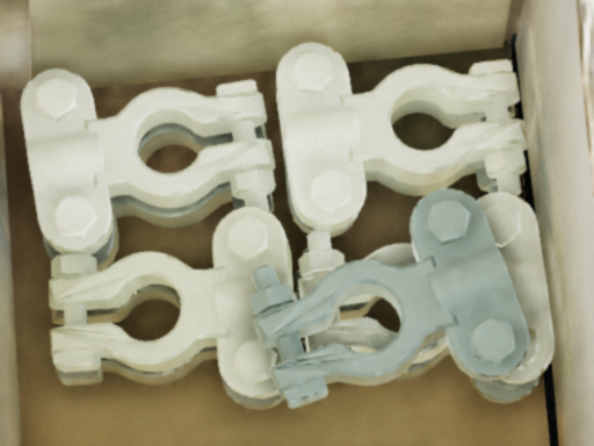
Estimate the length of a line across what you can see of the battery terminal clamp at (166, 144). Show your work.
Real size ≈ 5.8 cm
Opposite edges: (29, 168), (254, 130)
Size in the image = √((254 − 29)² + (168 − 130)²) = 228 px
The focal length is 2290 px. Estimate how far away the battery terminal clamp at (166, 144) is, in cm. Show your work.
Distance from the camera = focal length × real size / size in the image = 2290 × 5.8 / 228 = 58.3 cm
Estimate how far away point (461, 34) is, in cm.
59.8
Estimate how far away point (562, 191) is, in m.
0.545
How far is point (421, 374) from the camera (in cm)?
59.4
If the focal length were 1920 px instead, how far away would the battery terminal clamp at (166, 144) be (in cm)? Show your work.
Distance from the camera = focal length × real size / size in the image = 1920 × 5.8 / 228 = 48.8 cm
